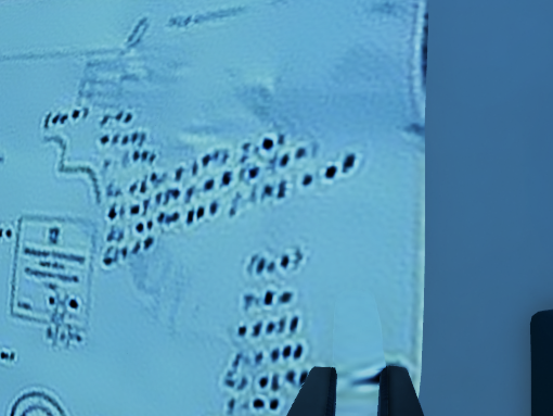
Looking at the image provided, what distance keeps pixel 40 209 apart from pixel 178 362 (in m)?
0.061

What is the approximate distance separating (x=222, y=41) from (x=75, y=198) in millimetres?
59

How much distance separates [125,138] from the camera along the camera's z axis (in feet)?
0.470

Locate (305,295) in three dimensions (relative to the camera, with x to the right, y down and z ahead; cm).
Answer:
(0.6, 1.8, 11.2)

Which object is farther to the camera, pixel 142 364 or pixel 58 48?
pixel 58 48

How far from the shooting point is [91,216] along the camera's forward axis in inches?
5.62

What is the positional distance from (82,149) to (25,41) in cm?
5.0

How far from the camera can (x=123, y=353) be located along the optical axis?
0.446 feet

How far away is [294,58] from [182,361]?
0.078 metres

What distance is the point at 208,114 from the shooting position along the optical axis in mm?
136

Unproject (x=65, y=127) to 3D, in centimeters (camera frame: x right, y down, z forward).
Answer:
(-6.2, -2.2, 14.9)

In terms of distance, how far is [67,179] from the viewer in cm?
14.6

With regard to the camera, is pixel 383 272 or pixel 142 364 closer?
pixel 383 272

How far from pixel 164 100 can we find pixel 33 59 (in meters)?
0.054

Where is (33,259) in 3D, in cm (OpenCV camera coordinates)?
(-7.1, 1.5, 14.6)

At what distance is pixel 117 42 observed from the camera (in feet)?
0.502

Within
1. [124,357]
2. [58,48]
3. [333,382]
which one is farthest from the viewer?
[58,48]

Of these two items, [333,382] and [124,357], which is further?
[124,357]

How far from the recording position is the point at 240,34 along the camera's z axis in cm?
13.9

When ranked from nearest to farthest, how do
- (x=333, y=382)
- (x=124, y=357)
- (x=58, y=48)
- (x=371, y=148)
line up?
(x=333, y=382), (x=371, y=148), (x=124, y=357), (x=58, y=48)

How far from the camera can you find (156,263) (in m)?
0.134

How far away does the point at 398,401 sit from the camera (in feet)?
0.275

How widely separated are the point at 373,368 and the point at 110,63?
11.3 centimetres
